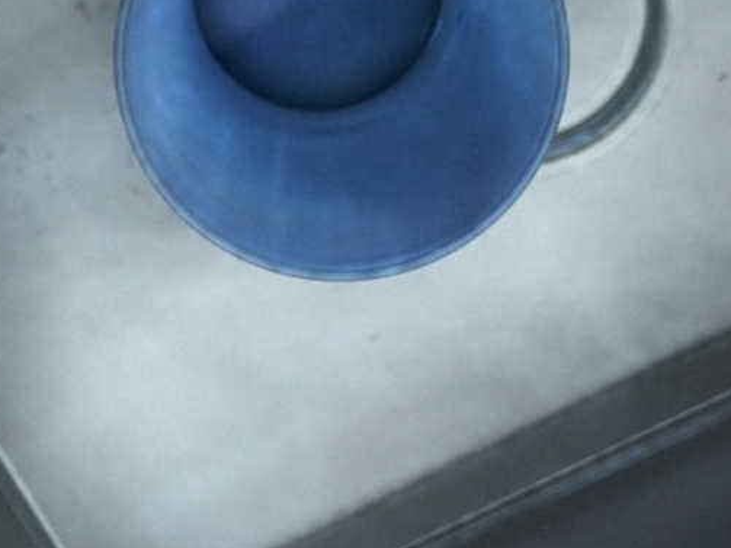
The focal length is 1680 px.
Operator: Tell me how far into the scene the blue cup seen at 278,67 sits, measured from the camera. Give it in m.
Robot: approx. 0.240 m
Operator: If I'm looking through this camera, how far away is the spot at 573,541 (m)?
Robot: approx. 0.253 m
Operator: Where along the depth axis is the spot at 628,458, counting from the camera (m)?
Robot: approx. 0.264 m
